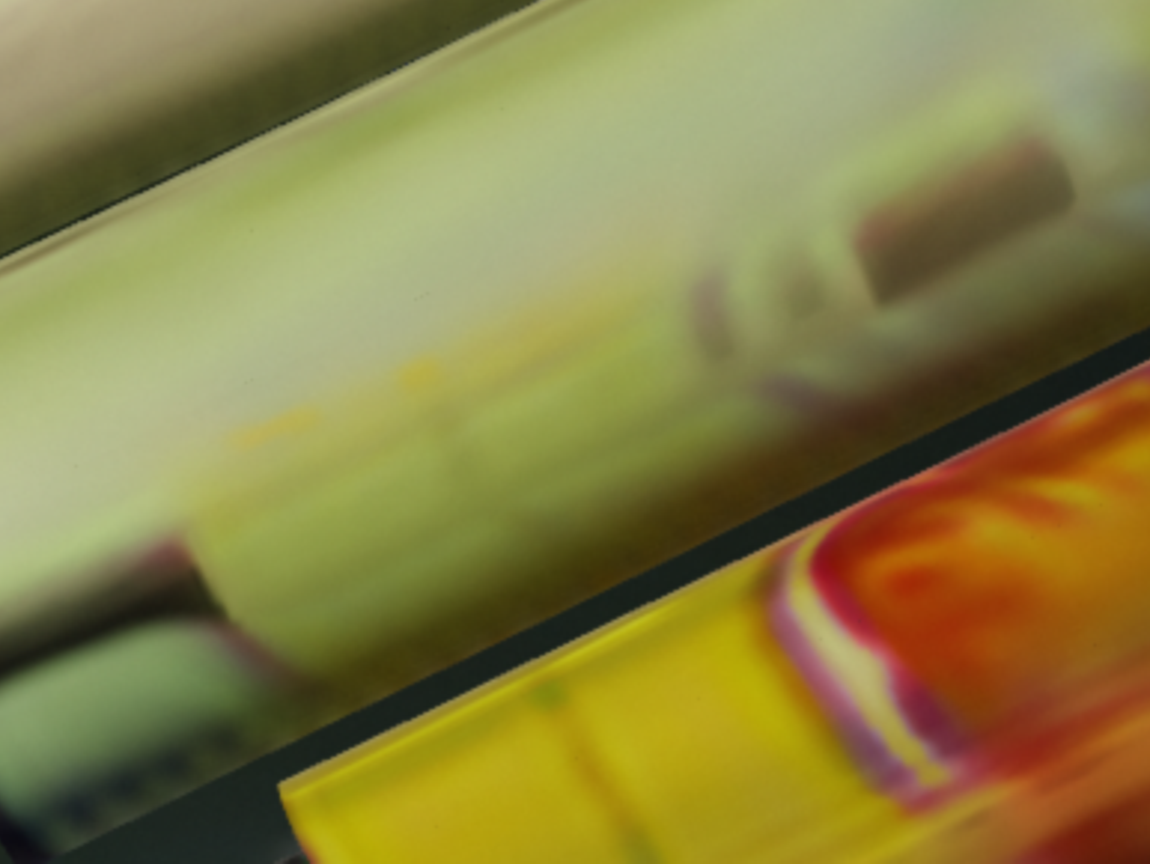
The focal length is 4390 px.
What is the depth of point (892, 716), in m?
0.352
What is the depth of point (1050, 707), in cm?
35.1
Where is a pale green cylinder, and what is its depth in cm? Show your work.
Pixel: (126, 594)
Edges: (490, 24), (736, 527)
Size in the image = sqrt((736 - 490)^2 + (527 - 24)^2) = 560 px
Physical size: about 4.9 cm
Depth = focal length * physical size / size in the image = 4390 * 4.9 / 560 = 38.4 cm
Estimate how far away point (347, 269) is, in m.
0.372
